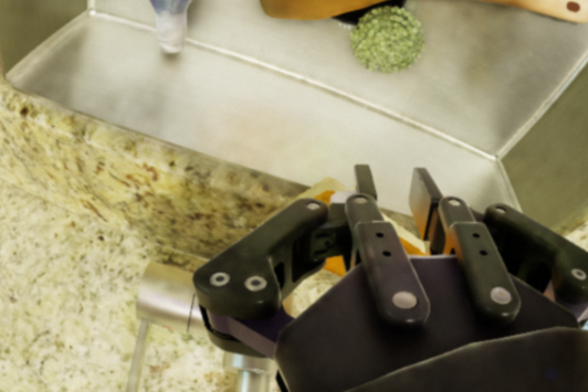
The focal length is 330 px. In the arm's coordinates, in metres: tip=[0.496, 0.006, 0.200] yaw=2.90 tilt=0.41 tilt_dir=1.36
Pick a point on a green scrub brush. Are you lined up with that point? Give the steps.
Green scrub brush: at (373, 31)
Spot straight below the gripper: (367, 45)
Offset right in the picture ≈ 0.003 m
Offset up in the picture ≈ 0.016 m
Picture right, in the arm's axes = (cos(yaw), sin(yaw)) = (cos(2.90), sin(2.90)) = (-0.971, 0.239)
Picture up, in the arm's axes = (-sin(yaw), cos(yaw)) = (-0.239, -0.971)
Move = offset right · picture right + offset up · picture up = 0.003 · (-0.971, 0.239) + 0.016 · (-0.239, -0.971) = (-0.007, -0.015) m
New position = tip + move = (0.496, 0.006) + (-0.007, -0.015) = (0.489, -0.009) m
Distance to move = √((-0.007)² + (-0.015)²) = 0.017 m
Lined up (within 0.02 m)? 0.017 < 0.02, so yes
